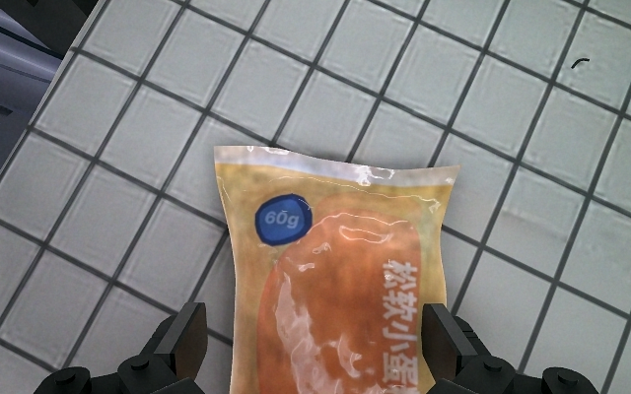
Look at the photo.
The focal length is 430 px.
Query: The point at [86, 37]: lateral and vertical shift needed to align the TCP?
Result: That's 121 mm left and 118 mm up.
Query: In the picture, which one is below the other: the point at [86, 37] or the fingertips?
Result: In the picture, the fingertips are below the point at [86, 37].
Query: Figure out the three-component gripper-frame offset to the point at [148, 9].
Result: 89 mm left, 133 mm up and 86 mm forward in the hand's frame.
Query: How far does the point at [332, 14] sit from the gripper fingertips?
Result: roughly 156 mm
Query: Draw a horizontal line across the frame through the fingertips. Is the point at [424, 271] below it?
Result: No.
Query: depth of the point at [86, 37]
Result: I'd estimate 228 mm.
